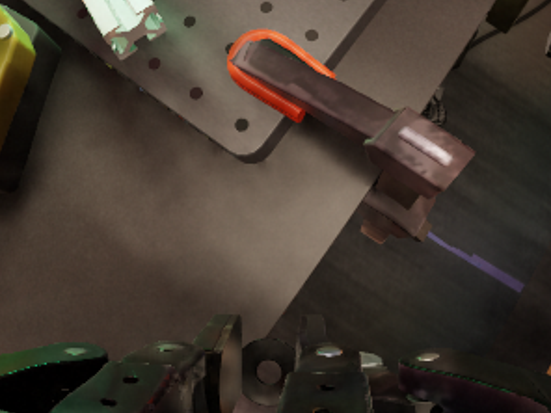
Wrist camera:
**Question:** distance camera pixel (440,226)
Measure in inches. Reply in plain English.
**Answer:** Its depth is about 41.5 inches.

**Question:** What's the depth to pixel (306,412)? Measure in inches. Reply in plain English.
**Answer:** It's roughly 2.5 inches from the lens.

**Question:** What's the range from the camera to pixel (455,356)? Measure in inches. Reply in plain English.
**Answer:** About 3.6 inches from the camera.

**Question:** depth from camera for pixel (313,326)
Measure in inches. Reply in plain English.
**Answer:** Roughly 5.2 inches from the viewpoint.

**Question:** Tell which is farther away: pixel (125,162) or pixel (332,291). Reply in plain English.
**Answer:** Pixel (332,291) is further.

